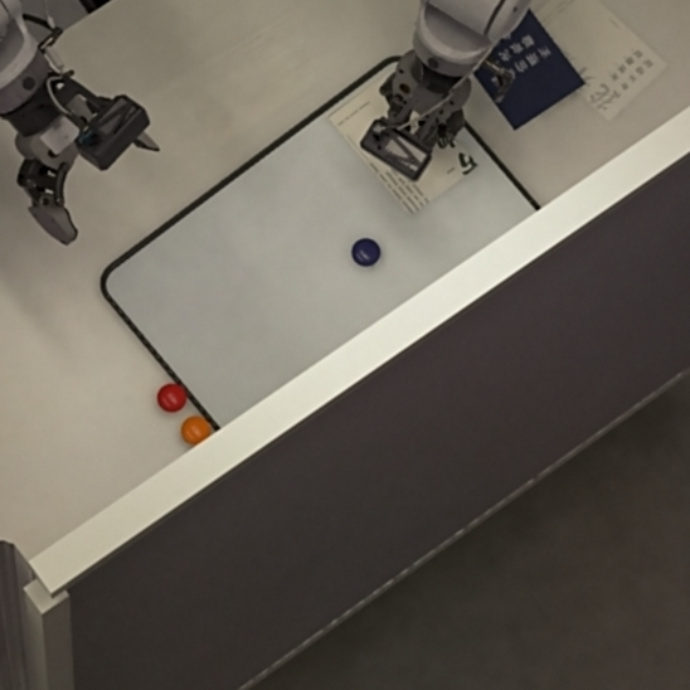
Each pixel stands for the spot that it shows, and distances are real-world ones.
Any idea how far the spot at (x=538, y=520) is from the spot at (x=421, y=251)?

0.78 meters

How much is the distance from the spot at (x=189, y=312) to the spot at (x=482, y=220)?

0.32 meters

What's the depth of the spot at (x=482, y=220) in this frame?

3.25 meters

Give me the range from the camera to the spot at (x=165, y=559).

2.35 meters

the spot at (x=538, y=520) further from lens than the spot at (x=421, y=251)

yep

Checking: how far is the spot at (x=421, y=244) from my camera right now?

3.24 meters

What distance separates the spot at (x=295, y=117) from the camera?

3.27 meters

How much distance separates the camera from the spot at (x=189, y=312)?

3.20 meters

